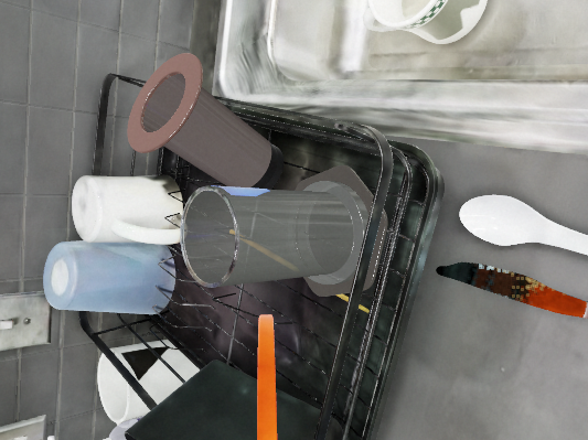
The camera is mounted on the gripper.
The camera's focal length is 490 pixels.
<question>Compute the depth of the translucent cup at (276,246) in camera coordinates. A rough figure will do.</question>
<answer>Around 30 cm</answer>
<question>Which is closer: the spot at (232,374), the spot at (162,263)?</question>
<answer>The spot at (232,374)</answer>
<question>How much distance separates the camera from the spot at (102,392)? A rough figure will do.</question>
<answer>Around 61 cm</answer>
<question>camera to the spot at (250,366) distance pls
A rough figure will do.</question>
<answer>Around 52 cm</answer>
<question>Find the distance between the spot at (456,159) and the camera. A rough figure will do.</question>
<answer>Around 37 cm</answer>
<question>Estimate how far from the lens the spot at (451,433) is. A rough figure will do.</question>
<answer>Around 38 cm</answer>
<question>In this picture, how far from the camera is the spot at (280,362)? A rough figure will do.</question>
<answer>Around 49 cm</answer>
